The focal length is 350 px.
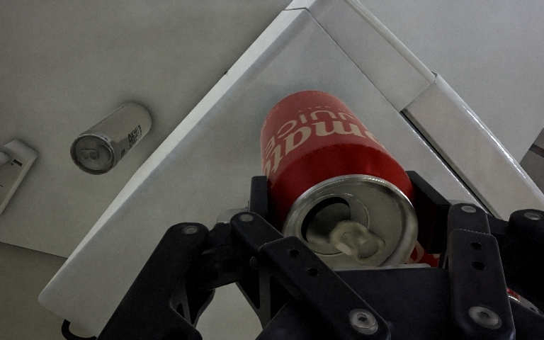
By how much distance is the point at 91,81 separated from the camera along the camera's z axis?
1.807 ft

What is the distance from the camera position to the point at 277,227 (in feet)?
0.47

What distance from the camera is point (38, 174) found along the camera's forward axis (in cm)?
61.5

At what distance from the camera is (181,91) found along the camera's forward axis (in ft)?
1.84

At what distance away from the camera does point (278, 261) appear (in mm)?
93

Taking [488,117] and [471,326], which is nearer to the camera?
[471,326]

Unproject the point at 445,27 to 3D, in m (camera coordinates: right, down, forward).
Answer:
(0.260, -0.212, 0.528)

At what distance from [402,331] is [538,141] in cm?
122.6

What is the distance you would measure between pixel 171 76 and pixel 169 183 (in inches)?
12.57

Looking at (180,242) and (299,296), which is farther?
(180,242)

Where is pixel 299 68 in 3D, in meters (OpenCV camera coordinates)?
(0.020, -0.071, 0.248)

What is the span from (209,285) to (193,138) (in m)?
0.17

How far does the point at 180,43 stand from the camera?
53.0 cm

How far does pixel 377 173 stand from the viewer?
0.13 metres

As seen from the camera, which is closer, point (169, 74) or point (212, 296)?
point (212, 296)

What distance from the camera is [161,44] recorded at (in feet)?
1.74

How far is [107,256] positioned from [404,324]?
29.1cm
